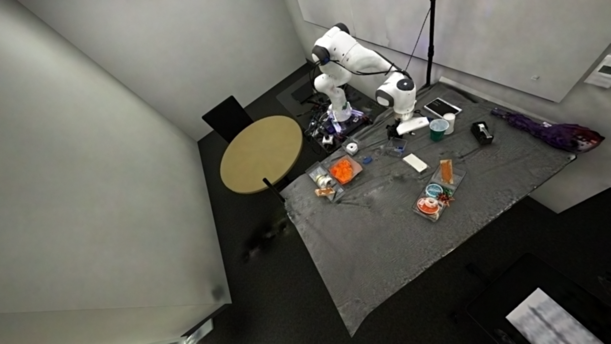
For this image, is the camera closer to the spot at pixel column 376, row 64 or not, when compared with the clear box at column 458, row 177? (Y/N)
Y
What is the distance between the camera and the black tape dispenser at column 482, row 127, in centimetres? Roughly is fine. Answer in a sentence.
From the viewpoint of this photo, the black tape dispenser at column 482, row 127 is 112 centimetres away.
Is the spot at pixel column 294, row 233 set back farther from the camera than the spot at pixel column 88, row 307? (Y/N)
Y
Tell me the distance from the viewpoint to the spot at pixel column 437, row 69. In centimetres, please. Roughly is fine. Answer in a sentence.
The spot at pixel column 437, row 69 appears at a camera distance of 146 centimetres.
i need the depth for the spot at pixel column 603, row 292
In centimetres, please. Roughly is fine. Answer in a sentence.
Relative to the camera, the spot at pixel column 603, row 292 sits at a depth of 115 centimetres.
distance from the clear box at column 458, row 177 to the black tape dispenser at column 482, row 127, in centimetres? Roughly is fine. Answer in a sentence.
As the crow flies, the clear box at column 458, row 177 to the black tape dispenser at column 482, row 127 is 34 centimetres.
